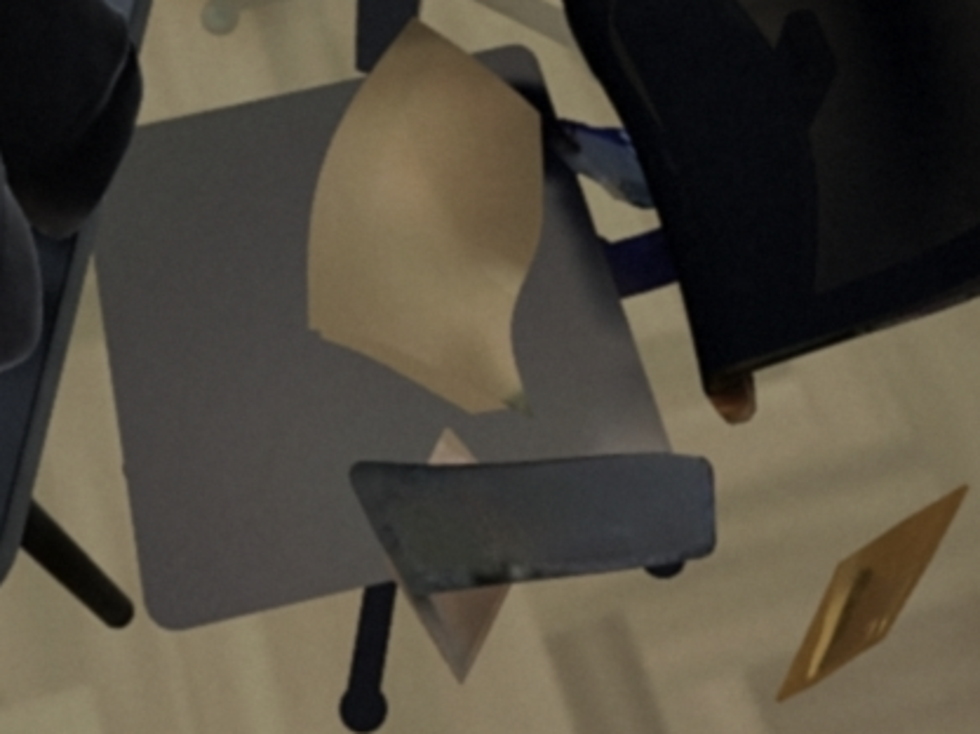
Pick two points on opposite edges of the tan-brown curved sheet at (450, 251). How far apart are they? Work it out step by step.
Physical size ≈ 25.2 cm
Edges: (390, 366), (530, 103)
Apparent size = sqrt((530 - 390)^2 + (366 - 103)^2) = 298 px
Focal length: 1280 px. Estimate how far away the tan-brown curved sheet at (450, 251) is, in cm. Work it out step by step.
Distance = focal length * physical size / apparent size = 1280 * 25.2 / 298 = 108.2 cm
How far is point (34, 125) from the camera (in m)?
0.76
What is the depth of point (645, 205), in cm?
112.4
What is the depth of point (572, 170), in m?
1.19
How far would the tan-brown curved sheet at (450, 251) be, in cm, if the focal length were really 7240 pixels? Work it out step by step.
Distance = focal length * physical size / apparent size = 7240 * 25.2 / 298 = 612.2 cm
